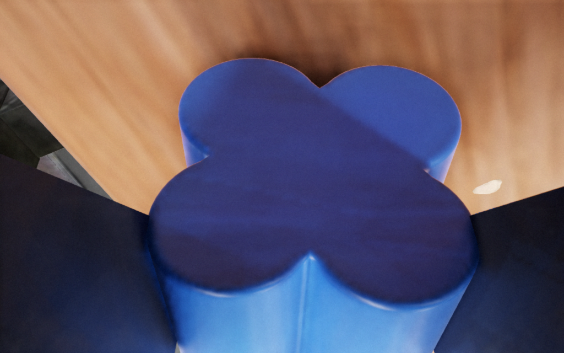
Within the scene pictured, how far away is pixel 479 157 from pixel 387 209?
0.05 m

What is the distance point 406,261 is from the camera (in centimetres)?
6.0

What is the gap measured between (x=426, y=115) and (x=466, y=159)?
0.121 feet

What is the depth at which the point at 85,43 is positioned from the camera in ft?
0.29

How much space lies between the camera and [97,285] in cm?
4.9

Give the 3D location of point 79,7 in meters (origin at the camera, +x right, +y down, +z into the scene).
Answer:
(-0.029, -0.024, 0.084)

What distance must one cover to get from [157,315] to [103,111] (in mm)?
44

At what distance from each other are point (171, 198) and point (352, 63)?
1.57 inches

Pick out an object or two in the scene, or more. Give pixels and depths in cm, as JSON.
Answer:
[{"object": "blue block", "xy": [325, 188], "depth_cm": 6.6}]

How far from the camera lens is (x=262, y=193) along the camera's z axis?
6.6cm

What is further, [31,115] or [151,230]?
[31,115]

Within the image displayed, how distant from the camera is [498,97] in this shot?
95 mm

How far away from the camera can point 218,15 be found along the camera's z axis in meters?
0.08

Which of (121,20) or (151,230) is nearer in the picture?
(151,230)

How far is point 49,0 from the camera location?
83mm

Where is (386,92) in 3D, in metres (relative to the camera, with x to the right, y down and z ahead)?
(0.014, -0.011, 0.076)

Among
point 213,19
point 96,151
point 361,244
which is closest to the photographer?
point 361,244

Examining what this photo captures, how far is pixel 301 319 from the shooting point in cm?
7.2
